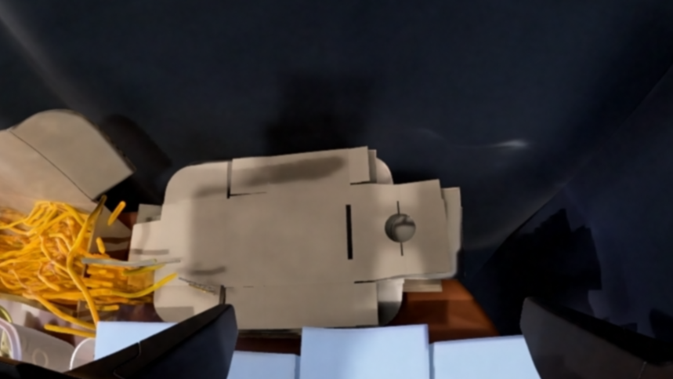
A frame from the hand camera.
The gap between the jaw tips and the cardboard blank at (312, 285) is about 15.5 centimetres.
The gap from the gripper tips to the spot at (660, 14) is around 28.4 centimetres.
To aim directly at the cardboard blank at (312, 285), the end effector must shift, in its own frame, down.
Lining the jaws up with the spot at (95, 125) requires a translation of 18.1 centimetres left and 6.5 centimetres up.
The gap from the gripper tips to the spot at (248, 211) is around 19.9 centimetres.
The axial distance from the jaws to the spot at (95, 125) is 12.5 centimetres.
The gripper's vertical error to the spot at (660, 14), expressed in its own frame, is 15.4 centimetres up.
